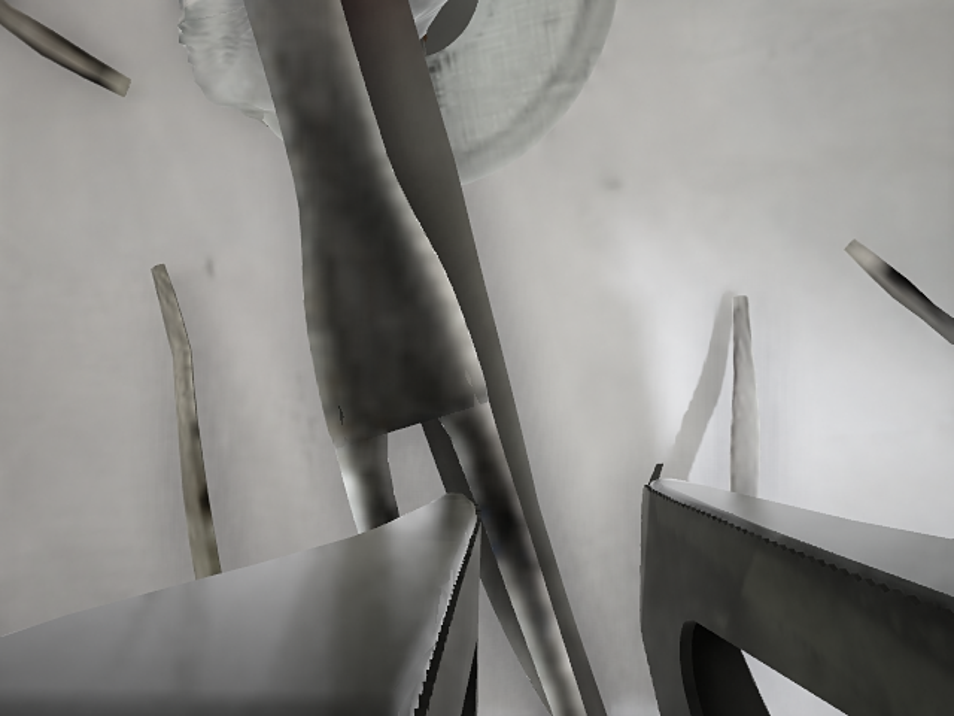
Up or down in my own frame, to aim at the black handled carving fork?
Up in the wrist-cam view.
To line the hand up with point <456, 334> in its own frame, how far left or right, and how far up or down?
The gripper should go 1.1 centimeters to the left and 2.1 centimeters up.
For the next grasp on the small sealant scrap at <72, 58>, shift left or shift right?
Left, as far as I can tell.
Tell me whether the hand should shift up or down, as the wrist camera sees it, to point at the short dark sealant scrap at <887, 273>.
Needs to go up.
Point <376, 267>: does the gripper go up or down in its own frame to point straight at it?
In the gripper frame, the vertical direction toward point <376, 267> is up.
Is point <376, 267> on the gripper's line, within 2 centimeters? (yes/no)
No
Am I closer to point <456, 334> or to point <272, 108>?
Point <456, 334> is nearer.
